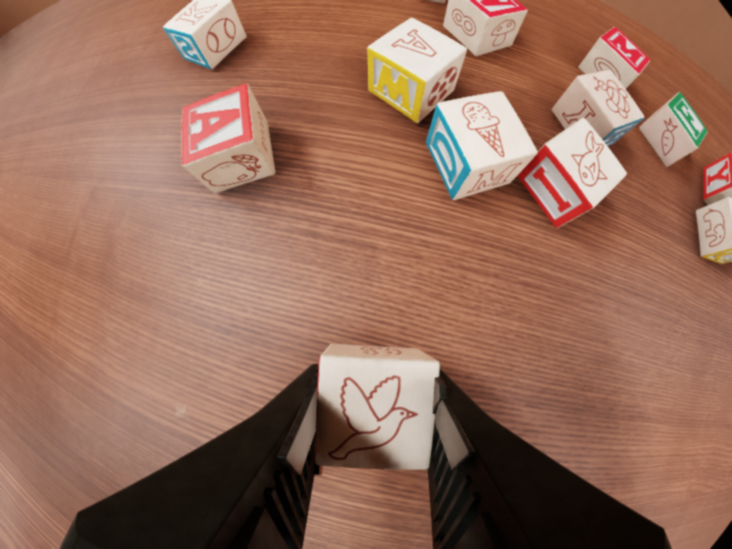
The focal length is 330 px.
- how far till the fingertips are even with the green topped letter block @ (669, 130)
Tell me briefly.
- 7.6 cm.
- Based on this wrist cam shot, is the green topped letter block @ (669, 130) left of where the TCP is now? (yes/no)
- no
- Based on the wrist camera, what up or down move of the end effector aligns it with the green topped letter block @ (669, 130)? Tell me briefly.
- Target offset 9.3 cm up.
